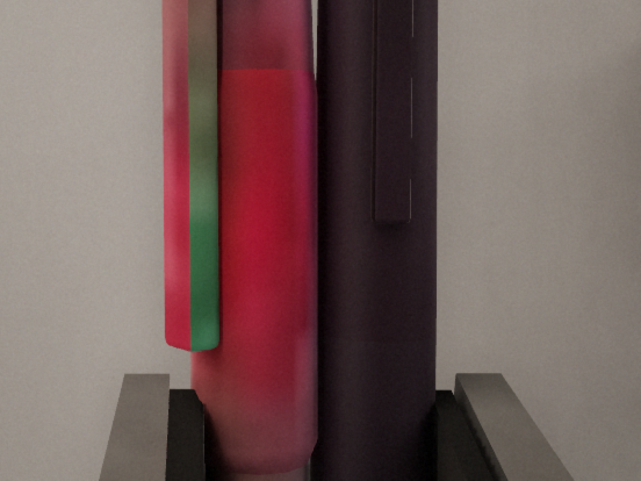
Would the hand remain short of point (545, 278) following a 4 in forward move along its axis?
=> nope
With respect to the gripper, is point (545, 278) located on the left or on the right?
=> right
